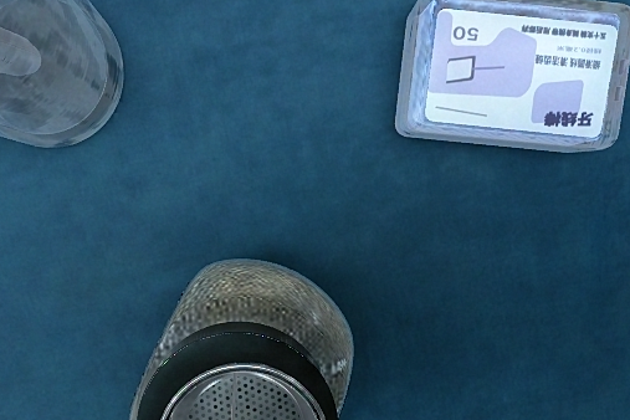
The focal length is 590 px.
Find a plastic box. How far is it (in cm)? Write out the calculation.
Location: (521, 51)
Endpoints: (402, 57), (626, 82)
Size in pixels = sqrt((626 - 402)**2 + (82 - 57)**2) = 225 px
Actual size ~ 9.1 cm
Depth = focal length * actual size / size in pixels = 590 * 9.1 / 225 = 23.9 cm
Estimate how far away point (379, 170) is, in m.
0.27
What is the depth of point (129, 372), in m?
0.28
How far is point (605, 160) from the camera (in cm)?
27.6
